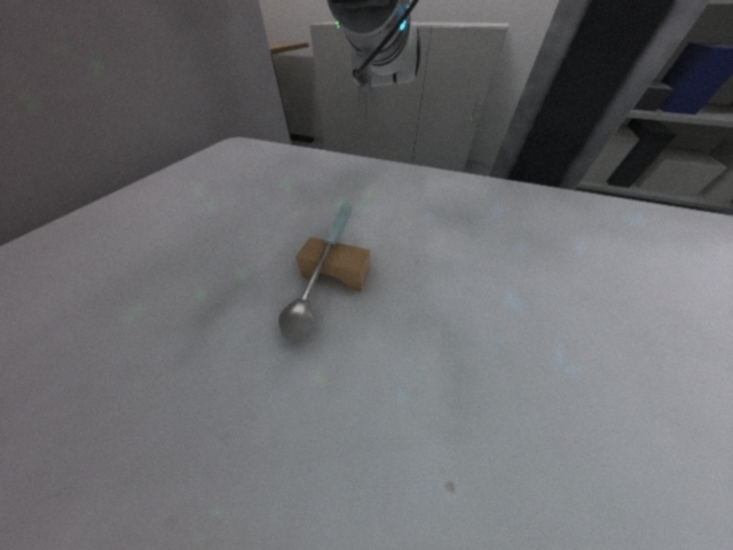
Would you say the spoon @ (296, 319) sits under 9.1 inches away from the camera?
yes
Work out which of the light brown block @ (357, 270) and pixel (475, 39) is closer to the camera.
the light brown block @ (357, 270)
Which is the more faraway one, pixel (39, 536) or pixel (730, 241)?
pixel (730, 241)
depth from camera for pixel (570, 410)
5.9 inches
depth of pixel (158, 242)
10.1 inches
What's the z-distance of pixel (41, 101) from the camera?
10.1 inches
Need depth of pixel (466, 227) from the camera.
10.8 inches
